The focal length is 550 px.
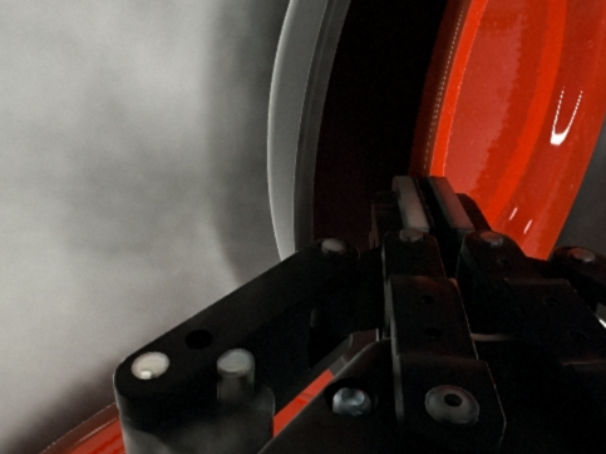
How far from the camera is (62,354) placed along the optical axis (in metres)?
0.193

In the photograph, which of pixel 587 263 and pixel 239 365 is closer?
pixel 239 365

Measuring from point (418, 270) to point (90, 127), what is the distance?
0.366ft

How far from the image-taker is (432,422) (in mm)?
68

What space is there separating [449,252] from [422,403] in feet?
0.224

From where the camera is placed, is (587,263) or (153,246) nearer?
(587,263)

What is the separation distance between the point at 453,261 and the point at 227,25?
4.32 inches

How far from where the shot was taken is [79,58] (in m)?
0.158

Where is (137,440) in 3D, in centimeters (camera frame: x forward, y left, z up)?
(8.6, 2.5, -3.3)

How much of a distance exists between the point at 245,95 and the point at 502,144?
137 mm

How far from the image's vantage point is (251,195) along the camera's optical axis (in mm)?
218

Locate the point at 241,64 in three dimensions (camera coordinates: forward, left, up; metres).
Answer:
(0.192, 0.022, 0.058)

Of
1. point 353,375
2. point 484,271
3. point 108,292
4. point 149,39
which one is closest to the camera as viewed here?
point 353,375

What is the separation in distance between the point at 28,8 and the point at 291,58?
0.071 metres

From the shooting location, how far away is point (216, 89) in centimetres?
19.0

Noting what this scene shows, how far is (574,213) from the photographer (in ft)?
1.187

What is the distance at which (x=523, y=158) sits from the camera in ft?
1.025

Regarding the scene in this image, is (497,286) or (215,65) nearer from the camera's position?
(497,286)

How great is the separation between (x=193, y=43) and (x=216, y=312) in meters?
0.110

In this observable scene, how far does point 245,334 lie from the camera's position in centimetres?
9.5

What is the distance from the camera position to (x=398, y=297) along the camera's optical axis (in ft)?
0.316

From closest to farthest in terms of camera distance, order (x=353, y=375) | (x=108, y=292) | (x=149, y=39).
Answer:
(x=353, y=375), (x=149, y=39), (x=108, y=292)

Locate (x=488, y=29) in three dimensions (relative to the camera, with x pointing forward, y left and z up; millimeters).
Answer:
(215, -75, 80)
